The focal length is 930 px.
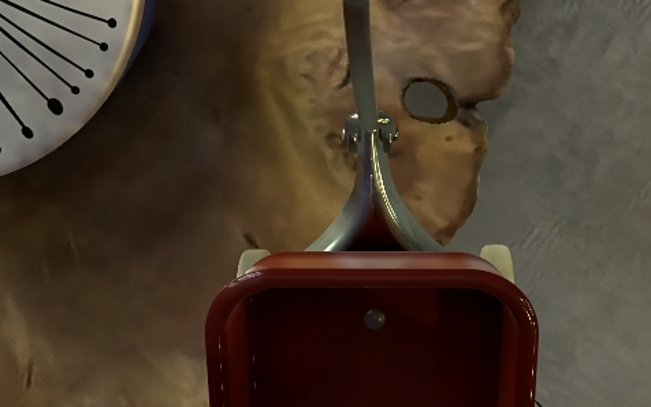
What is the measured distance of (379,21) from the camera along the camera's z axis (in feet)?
0.690

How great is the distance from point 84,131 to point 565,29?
0.130 meters

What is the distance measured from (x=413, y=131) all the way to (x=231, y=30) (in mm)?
54

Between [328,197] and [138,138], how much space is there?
56mm

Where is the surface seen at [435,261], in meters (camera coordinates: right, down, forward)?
(0.017, 0.009, 0.144)

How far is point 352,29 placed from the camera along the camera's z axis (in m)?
0.116

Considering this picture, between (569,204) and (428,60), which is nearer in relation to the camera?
(428,60)

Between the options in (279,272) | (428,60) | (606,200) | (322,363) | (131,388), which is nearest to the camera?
(279,272)

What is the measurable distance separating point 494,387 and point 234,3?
0.119 metres

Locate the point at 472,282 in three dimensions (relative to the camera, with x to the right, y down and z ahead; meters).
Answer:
(0.021, 0.011, 0.133)

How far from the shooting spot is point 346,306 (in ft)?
0.504

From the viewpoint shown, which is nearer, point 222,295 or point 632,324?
point 222,295

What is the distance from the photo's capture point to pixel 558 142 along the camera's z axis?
0.845ft

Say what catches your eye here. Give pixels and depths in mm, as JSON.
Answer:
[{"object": "red toy wagon", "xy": [371, 328], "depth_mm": 154}]

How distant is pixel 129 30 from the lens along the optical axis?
8.14 inches

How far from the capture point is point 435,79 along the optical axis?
0.206m

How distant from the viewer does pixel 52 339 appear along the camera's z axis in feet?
0.816

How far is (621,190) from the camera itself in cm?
26.0
